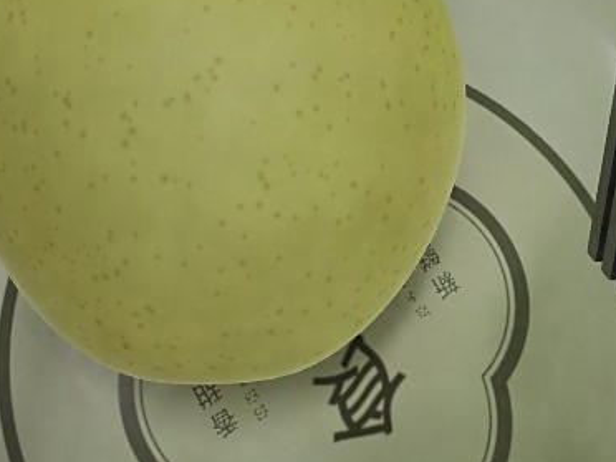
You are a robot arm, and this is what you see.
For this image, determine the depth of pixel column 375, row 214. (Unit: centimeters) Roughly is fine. 11
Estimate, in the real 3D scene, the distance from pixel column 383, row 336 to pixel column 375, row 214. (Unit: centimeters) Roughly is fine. 6
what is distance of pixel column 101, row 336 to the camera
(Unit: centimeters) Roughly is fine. 12
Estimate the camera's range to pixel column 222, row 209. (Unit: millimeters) 102
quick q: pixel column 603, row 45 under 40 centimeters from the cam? yep
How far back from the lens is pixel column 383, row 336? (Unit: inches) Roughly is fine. 7
